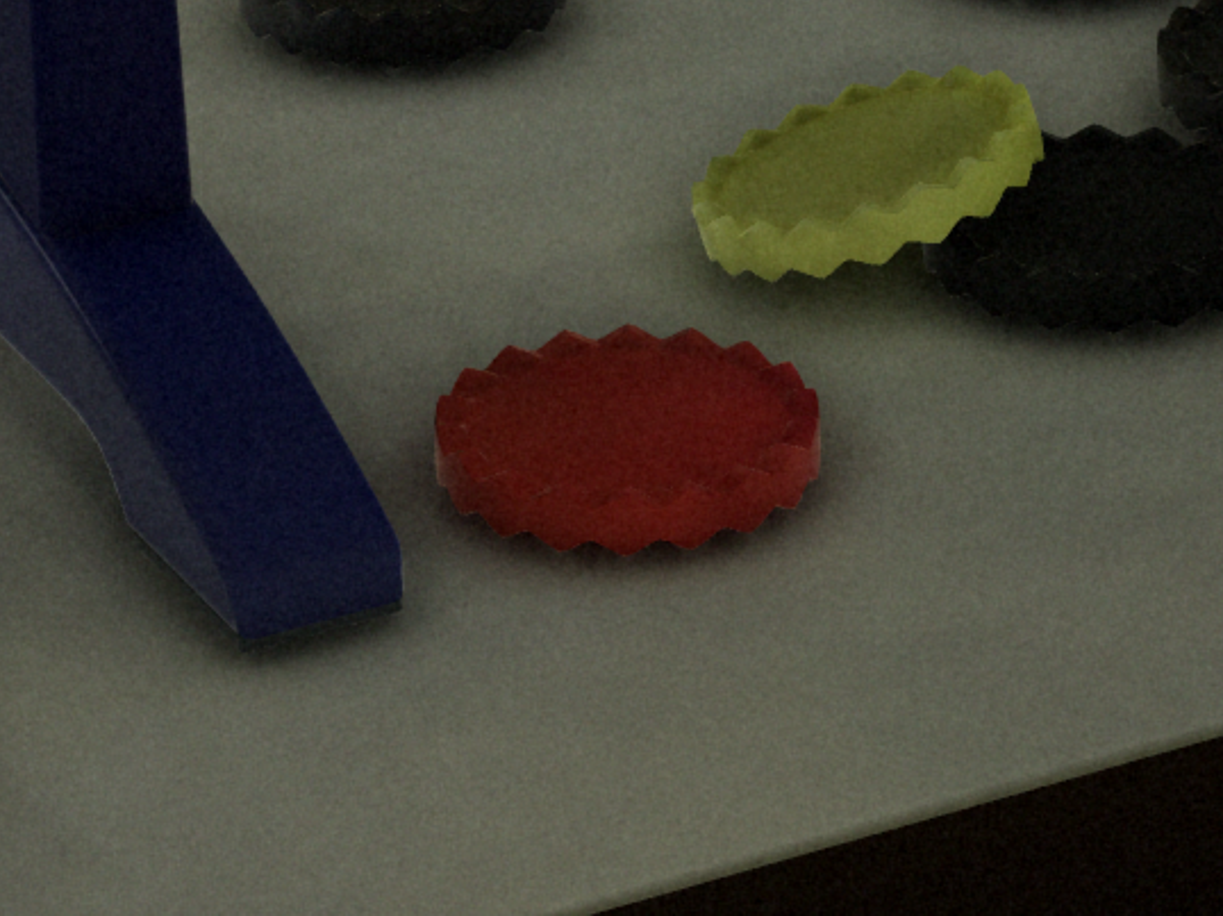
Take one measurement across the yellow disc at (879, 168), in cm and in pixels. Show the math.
Real size ~ 3.2 cm
Edge pixels: (700, 233), (1034, 113)
Size in the image = sqrt((1034 - 700)**2 + (233 - 113)**2) = 355 px
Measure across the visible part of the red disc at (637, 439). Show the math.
Real size ~ 3.2 cm
Edge pixels: (434, 439), (820, 439)
Size in the image = 820 - 434 = 386 px
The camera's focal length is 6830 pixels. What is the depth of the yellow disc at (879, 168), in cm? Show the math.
Depth = focal length * real size / size in the image = 6830 * 3.2 / 355 = 61.6 cm
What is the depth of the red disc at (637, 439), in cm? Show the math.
Depth = focal length * real size / size in the image = 6830 * 3.2 / 386 = 56.6 cm
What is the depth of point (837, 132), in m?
0.62
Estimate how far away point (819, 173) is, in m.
0.61
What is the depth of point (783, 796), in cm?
53.0
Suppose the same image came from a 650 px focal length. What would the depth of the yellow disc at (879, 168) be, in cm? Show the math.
Depth = focal length * real size / size in the image = 650 * 3.2 / 355 = 5.9 cm
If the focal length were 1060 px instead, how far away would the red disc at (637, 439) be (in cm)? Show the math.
Depth = focal length * real size / size in the image = 1060 * 3.2 / 386 = 8.8 cm
